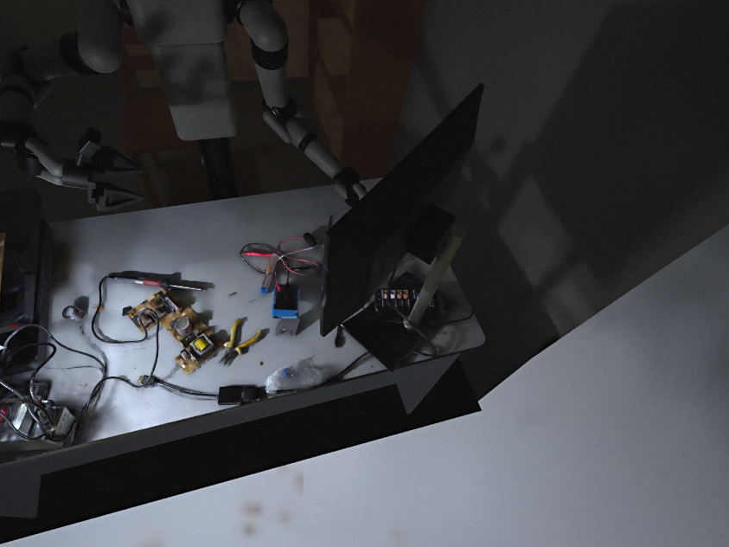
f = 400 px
Which is farther out, the black adapter at x=230, y=392 or the black monitor at x=401, y=216? The black adapter.
Looking at this photo, what's the depth of the clear plastic bag at x=302, y=370? ~95.2 centimetres.
Does the camera see the spot at pixel x=448, y=411 at a greater distance than the spot at pixel x=73, y=201? True or false? False.
In the actual world, the black monitor at x=401, y=216 is how far from the circuit board at x=164, y=304? ~68.8 centimetres.
In terms of distance from the camera, does the circuit board at x=164, y=304 exceed the spot at pixel x=339, y=250? True or false? True.
Depth estimate for the spot at pixel x=205, y=484, please. ~143.6 centimetres.
How far is the spot at pixel x=213, y=16 from me, looking through this camera? ~86.7 centimetres.
